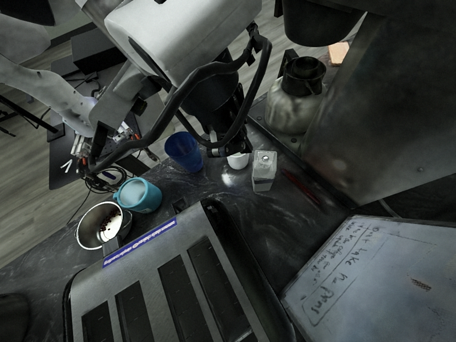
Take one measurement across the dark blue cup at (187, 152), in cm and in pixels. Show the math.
Real span ≈ 13.1 cm
Endpoints: (170, 135), (201, 167)
Apparent span = √((201 - 170)² + (167 - 135)²) = 45 px
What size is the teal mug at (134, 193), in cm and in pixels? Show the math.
Real span ≈ 11.0 cm
Endpoints: (121, 185), (157, 207)
Apparent span = √((157 - 121)² + (207 - 185)²) = 42 px
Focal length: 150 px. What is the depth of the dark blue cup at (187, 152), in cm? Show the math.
Depth = focal length × real span / apparent span = 150 × 13.1 / 45 = 43.7 cm
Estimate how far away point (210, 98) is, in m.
0.147
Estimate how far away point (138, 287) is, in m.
0.267
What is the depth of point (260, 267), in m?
0.235
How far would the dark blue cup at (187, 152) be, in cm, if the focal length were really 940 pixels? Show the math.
Depth = focal length × real span / apparent span = 940 × 13.1 / 45 = 273.6 cm
